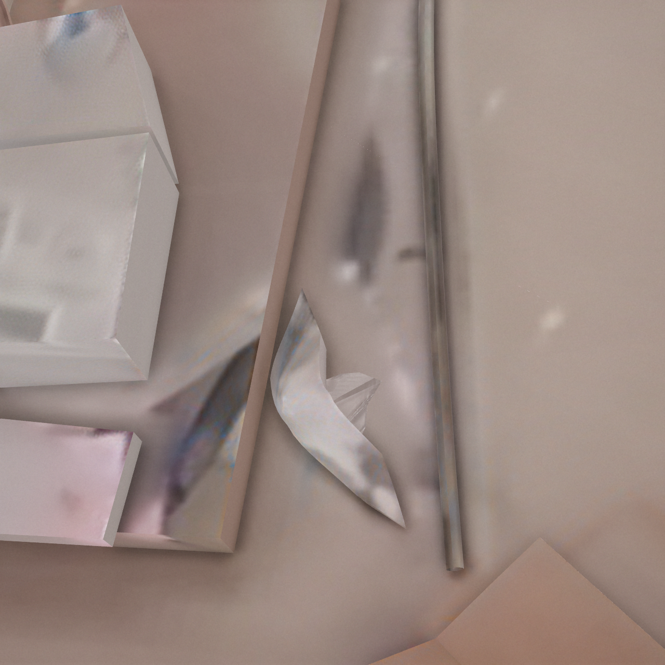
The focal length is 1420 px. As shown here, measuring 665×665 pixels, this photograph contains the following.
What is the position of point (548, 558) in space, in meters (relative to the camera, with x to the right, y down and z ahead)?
(0.113, 0.119, 0.743)

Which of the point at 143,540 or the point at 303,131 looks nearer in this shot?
the point at 143,540

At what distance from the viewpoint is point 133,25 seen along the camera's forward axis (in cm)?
88.9

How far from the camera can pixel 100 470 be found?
0.767 metres

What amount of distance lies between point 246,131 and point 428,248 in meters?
0.130

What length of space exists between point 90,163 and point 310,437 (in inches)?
7.66

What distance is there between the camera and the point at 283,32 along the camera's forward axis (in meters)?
0.877

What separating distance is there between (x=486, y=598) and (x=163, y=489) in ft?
0.610

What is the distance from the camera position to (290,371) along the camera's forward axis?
0.809 meters

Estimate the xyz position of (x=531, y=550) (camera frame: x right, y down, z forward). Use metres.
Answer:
(0.105, 0.115, 0.746)

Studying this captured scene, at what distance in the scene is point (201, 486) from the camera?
782mm

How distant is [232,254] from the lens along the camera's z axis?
2.719ft

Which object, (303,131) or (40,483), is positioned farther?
(303,131)

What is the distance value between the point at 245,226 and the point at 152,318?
0.081m

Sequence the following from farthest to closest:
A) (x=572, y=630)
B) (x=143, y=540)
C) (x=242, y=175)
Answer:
(x=242, y=175) > (x=143, y=540) > (x=572, y=630)

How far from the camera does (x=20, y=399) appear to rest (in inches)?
31.88

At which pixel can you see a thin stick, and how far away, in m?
(438,340), 0.828 m

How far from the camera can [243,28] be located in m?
0.881
